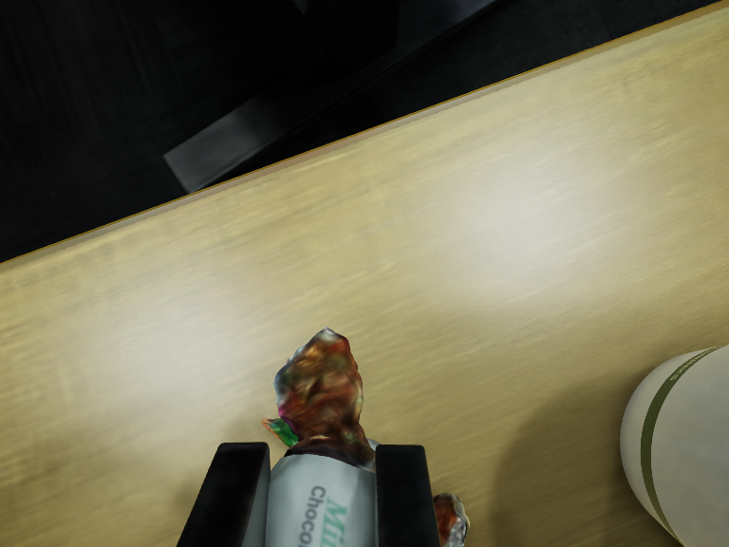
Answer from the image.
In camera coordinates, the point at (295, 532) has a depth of 9.2 centimeters.
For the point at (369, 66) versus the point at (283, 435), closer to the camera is the point at (283, 435).
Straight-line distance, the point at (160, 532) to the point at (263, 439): 4.2 centimeters.
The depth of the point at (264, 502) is 9.2 centimeters.
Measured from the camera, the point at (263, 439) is 21.0 centimeters away.
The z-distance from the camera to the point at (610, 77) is 22.3 centimeters.
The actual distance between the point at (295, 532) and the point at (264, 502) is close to 0.6 centimeters.
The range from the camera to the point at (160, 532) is 20.6 centimeters.
